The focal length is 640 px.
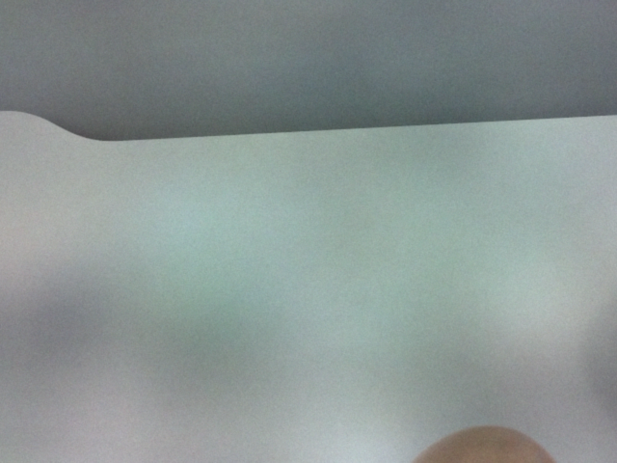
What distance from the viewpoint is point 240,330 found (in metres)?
0.288

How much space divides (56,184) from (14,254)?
0.042 m

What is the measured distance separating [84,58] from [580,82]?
266mm

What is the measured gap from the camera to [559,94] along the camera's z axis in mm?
361

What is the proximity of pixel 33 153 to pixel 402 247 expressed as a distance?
200 mm

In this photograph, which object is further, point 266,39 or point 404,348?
point 266,39

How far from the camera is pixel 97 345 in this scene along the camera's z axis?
288mm

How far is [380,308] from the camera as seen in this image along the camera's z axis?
0.290 metres

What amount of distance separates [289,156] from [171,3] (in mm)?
93

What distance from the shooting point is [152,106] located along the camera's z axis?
1.186 ft

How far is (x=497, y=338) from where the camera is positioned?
0.279 metres

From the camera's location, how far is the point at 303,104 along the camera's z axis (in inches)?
14.24

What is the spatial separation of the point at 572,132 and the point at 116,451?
0.879 ft

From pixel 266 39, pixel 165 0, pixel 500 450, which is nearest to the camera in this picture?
pixel 500 450

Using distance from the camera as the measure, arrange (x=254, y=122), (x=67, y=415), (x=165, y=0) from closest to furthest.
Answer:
(x=67, y=415) < (x=165, y=0) < (x=254, y=122)

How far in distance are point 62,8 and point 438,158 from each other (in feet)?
0.639

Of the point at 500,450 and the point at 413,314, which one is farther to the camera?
the point at 413,314

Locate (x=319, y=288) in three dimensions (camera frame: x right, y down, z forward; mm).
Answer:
(5, 26, 296)

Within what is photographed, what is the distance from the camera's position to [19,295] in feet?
0.992

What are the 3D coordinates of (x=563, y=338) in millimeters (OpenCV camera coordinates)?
(111, 47, 278)

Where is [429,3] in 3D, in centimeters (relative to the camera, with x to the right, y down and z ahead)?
(5.7, -10.8, 30.3)

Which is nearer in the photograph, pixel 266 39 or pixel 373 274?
pixel 373 274

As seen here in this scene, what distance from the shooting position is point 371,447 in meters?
0.259
